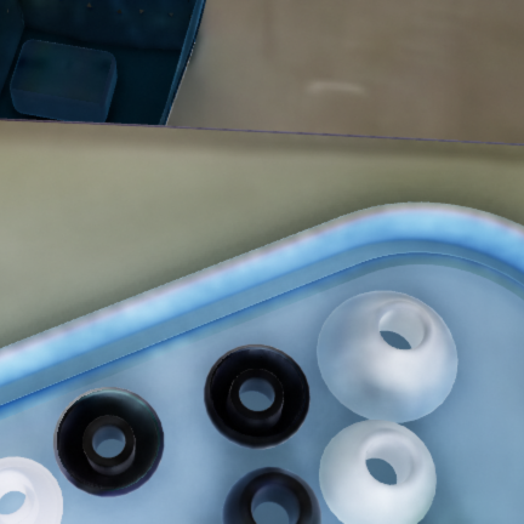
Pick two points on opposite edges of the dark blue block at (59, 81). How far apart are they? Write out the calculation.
Physical size ≈ 10.3 cm
Edge pixels: (13, 74), (113, 90)
Size in pixels = √((113 − 13)² + (90 − 74)²) = 101 px
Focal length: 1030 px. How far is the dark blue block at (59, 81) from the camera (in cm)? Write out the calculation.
Distance from the camera = focal length × physical size / size in pixels = 1030 × 10.3 / 101 = 105.0 cm
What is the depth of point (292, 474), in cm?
12.7
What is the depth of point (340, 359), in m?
0.14
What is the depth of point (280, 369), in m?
0.14
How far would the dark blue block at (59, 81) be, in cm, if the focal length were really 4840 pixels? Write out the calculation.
Distance from the camera = focal length × physical size / size in pixels = 4840 × 10.3 / 101 = 493.6 cm
